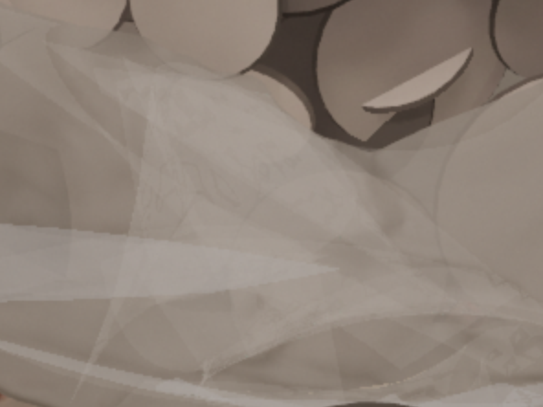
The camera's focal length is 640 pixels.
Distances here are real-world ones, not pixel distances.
distance from the point at [525, 13] to the point at [432, 81] is roughly 27 mm
The point at [432, 81] is at a depth of 154 mm.
The point at [476, 32] lies at roughly 152 mm from the camera.
Seen from the camera, the point at [432, 37] lies at a depth of 151 mm.
Checking the point at [351, 114] against the point at [525, 13], the one with less depth is the point at [525, 13].
In the real scene, the point at [351, 114] and the point at [432, 37] are separated by 27 mm, point to point.
